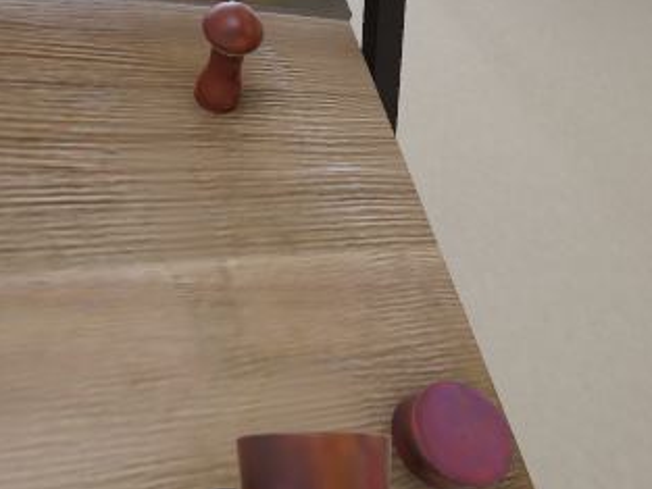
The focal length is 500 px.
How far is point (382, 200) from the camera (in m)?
0.260
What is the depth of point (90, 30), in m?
0.276
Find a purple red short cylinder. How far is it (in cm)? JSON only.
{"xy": [482, 448], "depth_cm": 18.3}
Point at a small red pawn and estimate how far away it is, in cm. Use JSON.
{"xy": [215, 84], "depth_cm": 25.1}
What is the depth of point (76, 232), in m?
0.209
